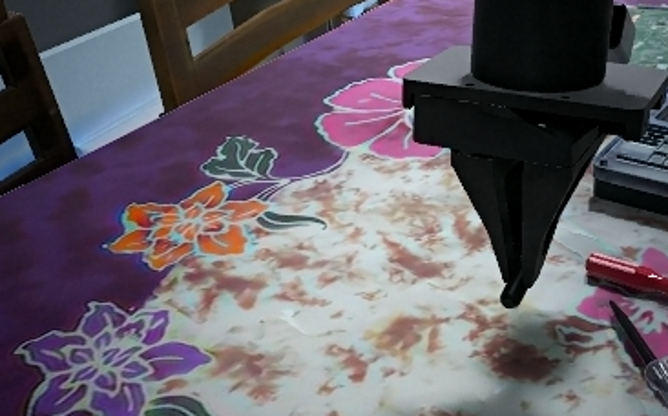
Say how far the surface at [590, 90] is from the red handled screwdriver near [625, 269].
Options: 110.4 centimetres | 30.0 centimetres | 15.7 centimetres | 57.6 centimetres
15.7 centimetres

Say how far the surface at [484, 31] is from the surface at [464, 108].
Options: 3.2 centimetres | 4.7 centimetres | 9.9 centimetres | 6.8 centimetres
3.2 centimetres

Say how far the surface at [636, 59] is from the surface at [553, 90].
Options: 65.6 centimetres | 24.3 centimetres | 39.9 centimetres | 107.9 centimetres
39.9 centimetres

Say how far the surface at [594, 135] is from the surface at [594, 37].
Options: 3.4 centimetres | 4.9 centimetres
4.9 centimetres

